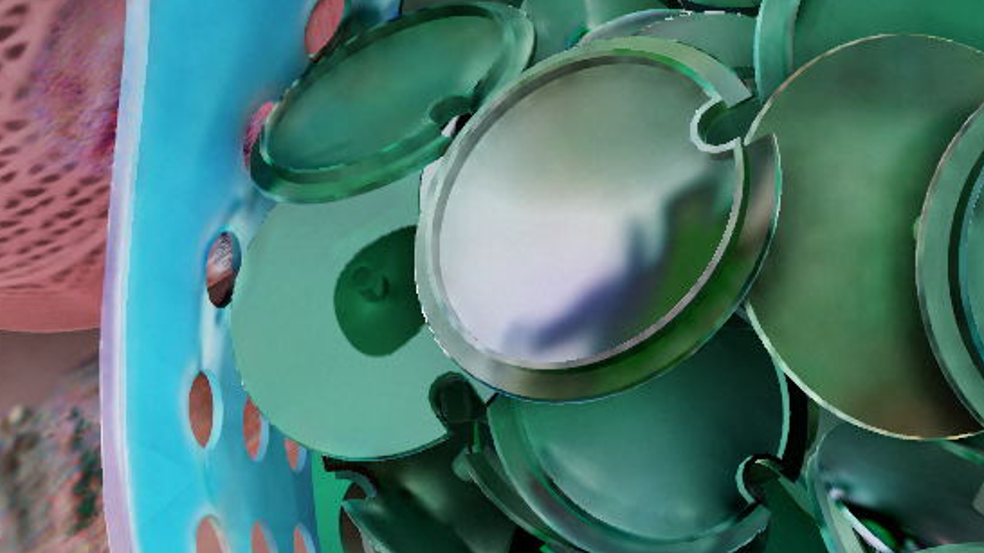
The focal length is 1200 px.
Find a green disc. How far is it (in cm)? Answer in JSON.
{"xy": [390, 107], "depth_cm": 28.9}
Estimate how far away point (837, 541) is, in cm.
26.6
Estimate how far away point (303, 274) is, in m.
0.280
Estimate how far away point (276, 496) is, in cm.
33.8
